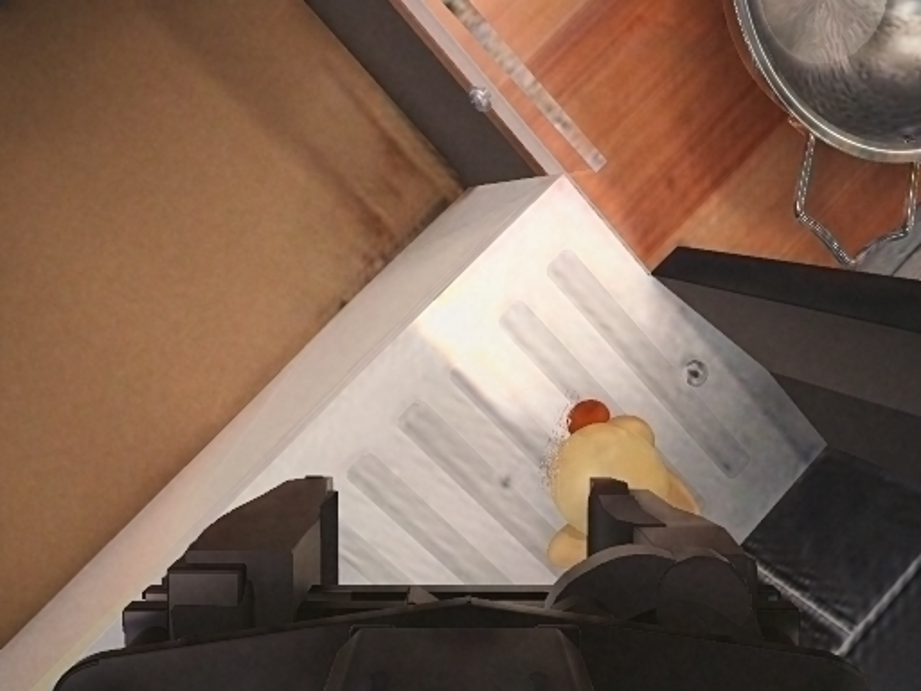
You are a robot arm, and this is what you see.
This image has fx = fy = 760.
to reach the surface at x=205, y=27 the gripper should move how much each direction in its frame
(in millimetres)
=> Left by 85 millimeters, then up by 143 millimeters, then forward by 104 millimeters
In this picture, the surface at x=18, y=333 is left of the gripper or right?
=> Left
Which way and how far, horizontally and vertically, to line the fingers up with the surface at x=628, y=45 (millimetres)?
=> Right by 42 millimeters, then up by 115 millimeters
